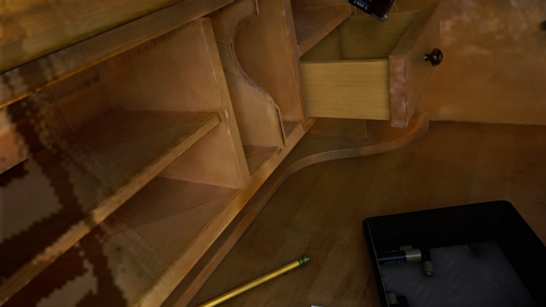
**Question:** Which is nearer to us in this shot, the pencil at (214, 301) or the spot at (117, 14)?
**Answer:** the spot at (117, 14)

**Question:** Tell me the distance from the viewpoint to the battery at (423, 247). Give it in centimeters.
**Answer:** 49.2 cm

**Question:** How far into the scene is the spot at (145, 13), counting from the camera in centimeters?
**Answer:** 20.4 cm

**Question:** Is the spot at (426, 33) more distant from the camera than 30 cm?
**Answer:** yes

